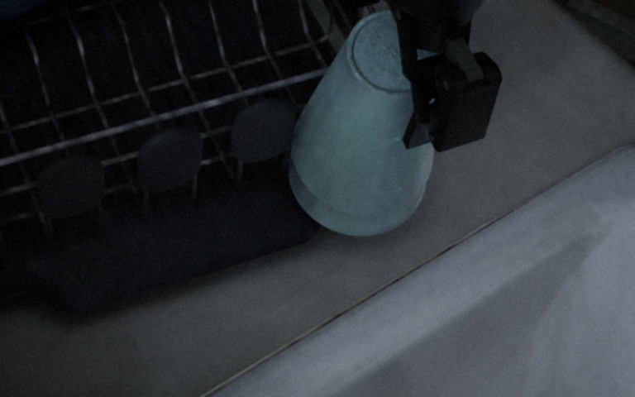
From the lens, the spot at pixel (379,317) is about 38.9 inches away.
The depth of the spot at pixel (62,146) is 36.9 inches.
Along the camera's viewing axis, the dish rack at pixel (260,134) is 37.6 inches out.
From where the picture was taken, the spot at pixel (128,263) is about 39.5 inches away.
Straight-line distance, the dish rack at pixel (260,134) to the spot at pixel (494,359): 9.4 inches.
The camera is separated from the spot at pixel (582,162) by 43.1 inches.
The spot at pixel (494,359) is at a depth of 42.0 inches.
